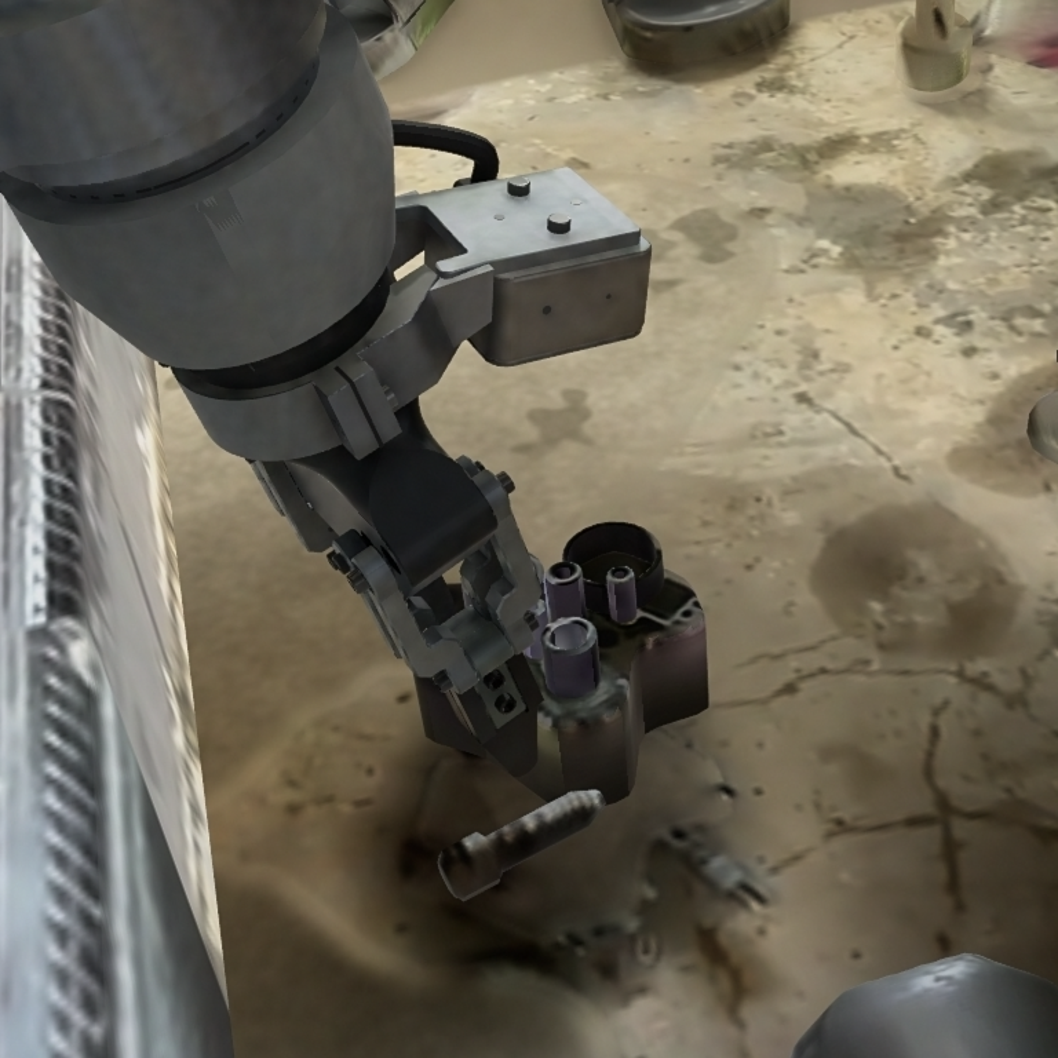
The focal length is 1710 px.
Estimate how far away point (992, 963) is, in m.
0.460
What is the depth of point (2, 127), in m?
0.302
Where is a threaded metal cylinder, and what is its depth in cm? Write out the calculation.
Position in the image: (554, 824)
Edge pixels: (443, 880), (603, 796)
Size in the image = √((603 − 443)² + (880 − 796)²) = 181 px
True size ≈ 5.5 cm
Depth = focal length × true size ÷ size in the image = 1710 × 5.5 ÷ 181 = 52.0 cm
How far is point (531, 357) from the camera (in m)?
0.392
